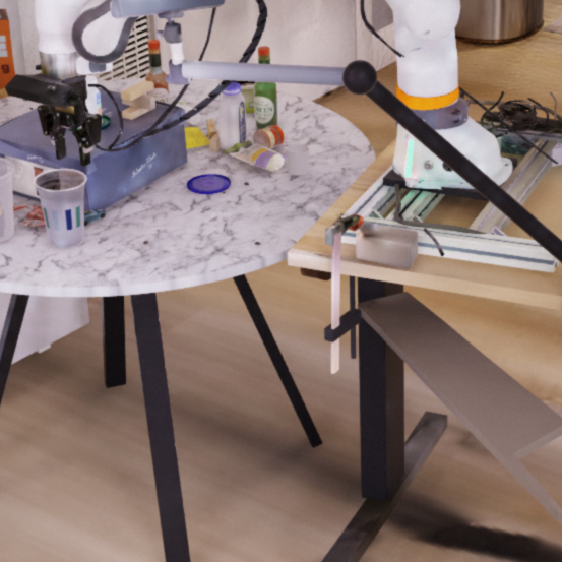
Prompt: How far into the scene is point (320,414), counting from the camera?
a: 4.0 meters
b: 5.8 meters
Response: a

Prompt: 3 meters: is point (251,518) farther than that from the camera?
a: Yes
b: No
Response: a

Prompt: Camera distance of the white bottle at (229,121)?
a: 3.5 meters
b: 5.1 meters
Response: a

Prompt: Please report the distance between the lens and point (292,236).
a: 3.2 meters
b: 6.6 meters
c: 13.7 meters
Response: a

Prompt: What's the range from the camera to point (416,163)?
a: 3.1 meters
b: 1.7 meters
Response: a

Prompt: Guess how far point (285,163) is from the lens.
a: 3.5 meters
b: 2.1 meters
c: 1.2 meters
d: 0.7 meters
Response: a

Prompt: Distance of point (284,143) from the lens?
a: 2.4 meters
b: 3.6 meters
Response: b

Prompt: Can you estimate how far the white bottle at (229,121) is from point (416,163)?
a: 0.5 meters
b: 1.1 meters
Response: a

